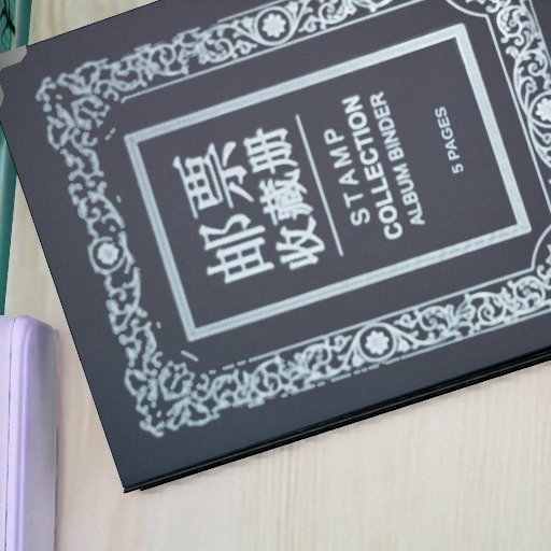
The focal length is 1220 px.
What distance is the spot at column 537, row 140 from the camera at?
Answer: 0.667 meters.
How far back from the lens is the spot at column 189, row 495?
Answer: 0.721 meters.
Say the depth of the spot at column 175, row 267.
Answer: 0.674 meters.
is the spot at column 188, row 13 closer than 2 meters to the camera
Reply YES or NO.
Answer: YES.
distance from camera to the spot at column 184, row 109?
Answer: 0.674 meters.
how far away is the spot at column 184, row 540 from the spot at column 188, row 13
Answer: 0.304 meters.
Next, the distance between the spot at column 184, row 109 and the spot at column 189, row 495.
Answer: 0.227 meters.
So how far away from us is the spot at column 184, row 540 in this picture?
Answer: 0.717 meters.
